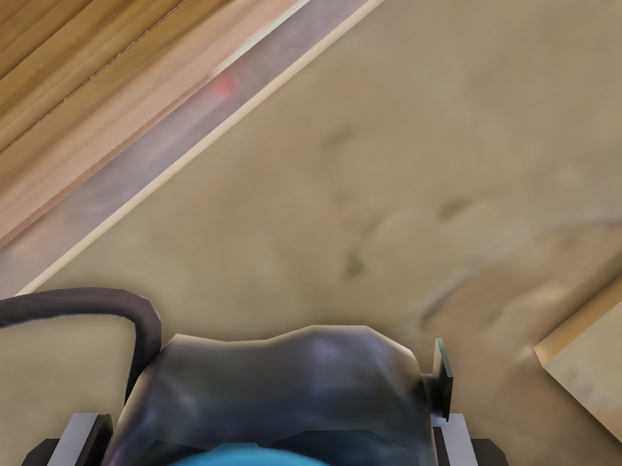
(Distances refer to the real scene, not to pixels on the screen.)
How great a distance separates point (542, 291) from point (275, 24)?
750 mm

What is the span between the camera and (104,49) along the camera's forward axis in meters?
0.873

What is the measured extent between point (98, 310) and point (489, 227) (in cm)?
8.2

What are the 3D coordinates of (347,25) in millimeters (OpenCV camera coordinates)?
(7, -40, 168)

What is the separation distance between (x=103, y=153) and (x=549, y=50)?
0.783m

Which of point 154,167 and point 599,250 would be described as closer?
point 599,250

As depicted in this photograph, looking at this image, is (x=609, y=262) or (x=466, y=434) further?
(x=609, y=262)

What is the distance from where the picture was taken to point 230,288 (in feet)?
0.612

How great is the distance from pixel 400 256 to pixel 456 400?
3.8 centimetres

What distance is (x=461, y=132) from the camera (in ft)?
0.573

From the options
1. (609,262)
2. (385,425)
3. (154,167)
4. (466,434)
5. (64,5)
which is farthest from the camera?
(154,167)

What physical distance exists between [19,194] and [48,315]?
2.644ft

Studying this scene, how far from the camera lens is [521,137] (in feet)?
0.573

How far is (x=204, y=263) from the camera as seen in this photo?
18.5 cm

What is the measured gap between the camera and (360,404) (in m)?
0.142

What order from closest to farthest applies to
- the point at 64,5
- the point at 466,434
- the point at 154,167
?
the point at 466,434 → the point at 64,5 → the point at 154,167

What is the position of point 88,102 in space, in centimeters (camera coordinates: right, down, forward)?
(-22.8, -13.3, 88.4)

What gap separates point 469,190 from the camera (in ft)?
0.586

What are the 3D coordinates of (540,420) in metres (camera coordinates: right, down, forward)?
(0.053, 0.043, 0.197)

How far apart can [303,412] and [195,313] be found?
2.14 inches

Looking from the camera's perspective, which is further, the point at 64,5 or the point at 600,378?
the point at 64,5

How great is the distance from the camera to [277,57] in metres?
0.966

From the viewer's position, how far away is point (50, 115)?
34.99 inches
